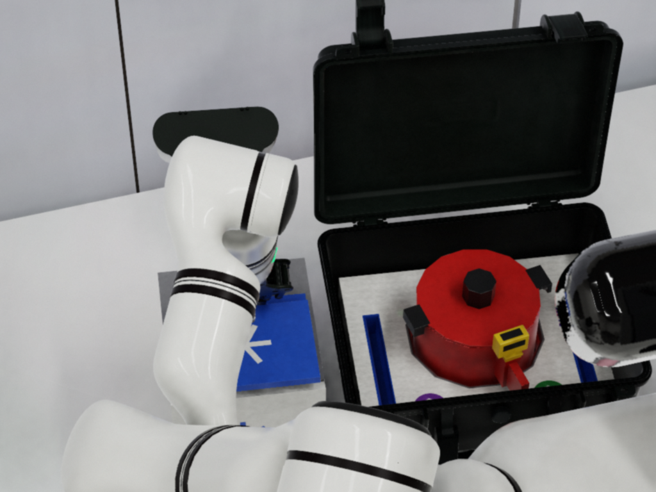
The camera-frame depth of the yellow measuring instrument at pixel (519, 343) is 170cm.
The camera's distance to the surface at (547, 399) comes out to 169cm.
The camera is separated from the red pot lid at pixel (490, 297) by 173cm.
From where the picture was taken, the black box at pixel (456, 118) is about 176cm away.
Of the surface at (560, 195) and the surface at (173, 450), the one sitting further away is the surface at (560, 195).
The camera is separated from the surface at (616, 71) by 171cm.
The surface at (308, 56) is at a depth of 190cm.
